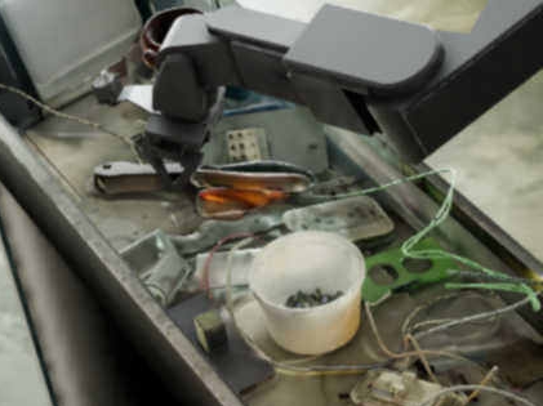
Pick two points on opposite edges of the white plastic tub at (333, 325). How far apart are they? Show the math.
True size ~ 13.0 cm
Edge pixels: (306, 231), (306, 354)
Size in pixels = 354 - 231 = 123 px
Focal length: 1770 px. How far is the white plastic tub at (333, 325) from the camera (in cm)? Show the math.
Depth = focal length * true size / size in pixels = 1770 * 13.0 / 123 = 187.1 cm
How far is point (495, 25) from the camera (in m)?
1.643
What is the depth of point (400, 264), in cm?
188.6
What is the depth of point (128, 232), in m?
1.997
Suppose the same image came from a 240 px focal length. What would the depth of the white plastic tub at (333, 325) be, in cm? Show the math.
Depth = focal length * true size / size in pixels = 240 * 13.0 / 123 = 25.4 cm
